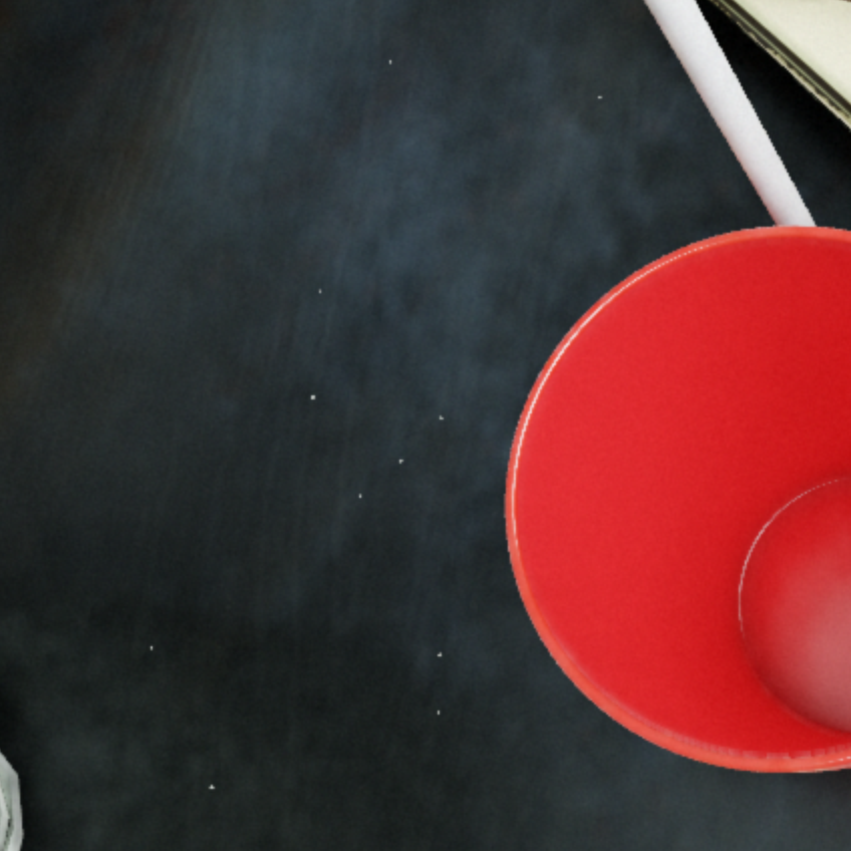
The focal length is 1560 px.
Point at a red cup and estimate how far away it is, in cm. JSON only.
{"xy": [771, 436], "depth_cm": 28.8}
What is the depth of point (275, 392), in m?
0.369
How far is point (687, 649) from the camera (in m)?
0.276
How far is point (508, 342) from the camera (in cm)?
34.9
